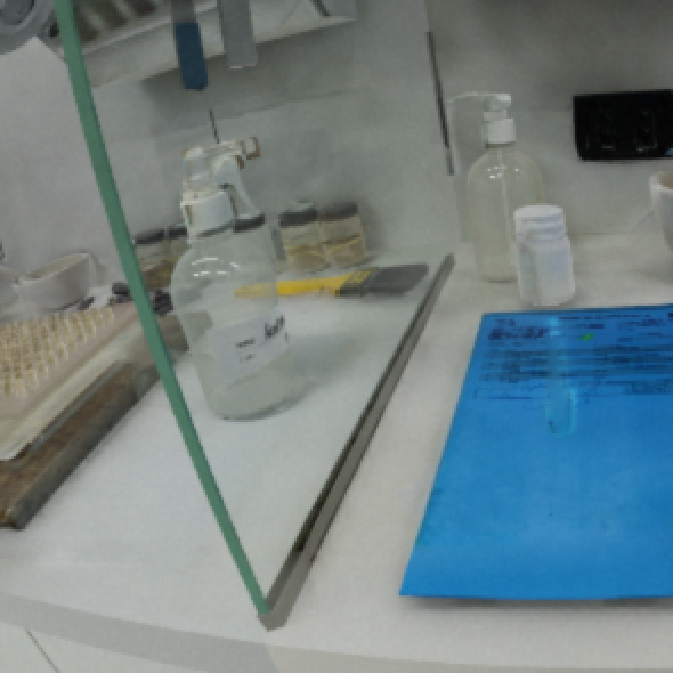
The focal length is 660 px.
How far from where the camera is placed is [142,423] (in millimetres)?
524

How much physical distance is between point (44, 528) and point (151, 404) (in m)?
0.163

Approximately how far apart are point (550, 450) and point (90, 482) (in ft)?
1.066

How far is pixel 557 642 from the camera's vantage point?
0.244m

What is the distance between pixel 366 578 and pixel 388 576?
0.012 m

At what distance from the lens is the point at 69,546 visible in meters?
0.387

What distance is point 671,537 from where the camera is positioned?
0.265m

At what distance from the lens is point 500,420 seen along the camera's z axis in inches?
15.31

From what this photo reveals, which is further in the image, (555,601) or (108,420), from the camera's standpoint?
(108,420)

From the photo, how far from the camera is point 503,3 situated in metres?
0.645

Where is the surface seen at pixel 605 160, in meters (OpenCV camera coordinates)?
(0.298, -0.204, 0.678)

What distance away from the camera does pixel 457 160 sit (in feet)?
2.435

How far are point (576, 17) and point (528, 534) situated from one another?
0.581m

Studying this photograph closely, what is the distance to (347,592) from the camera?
0.303 m

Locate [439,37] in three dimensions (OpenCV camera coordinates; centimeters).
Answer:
(10.8, -34.1, 68.5)
